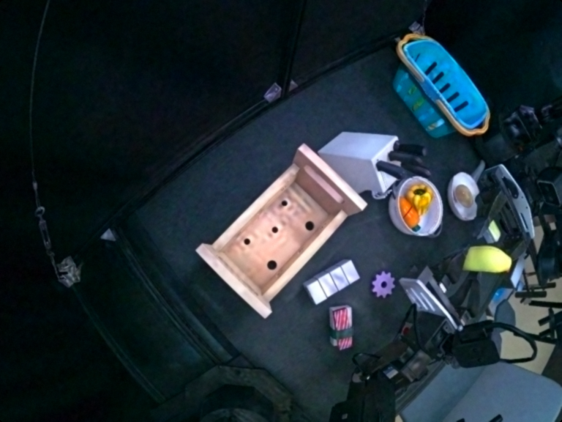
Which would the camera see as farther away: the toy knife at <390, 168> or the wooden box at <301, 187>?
wooden box
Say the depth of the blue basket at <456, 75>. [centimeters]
43.0
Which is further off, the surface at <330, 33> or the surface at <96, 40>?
surface at <330, 33>
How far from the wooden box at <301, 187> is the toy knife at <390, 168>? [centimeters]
17.6
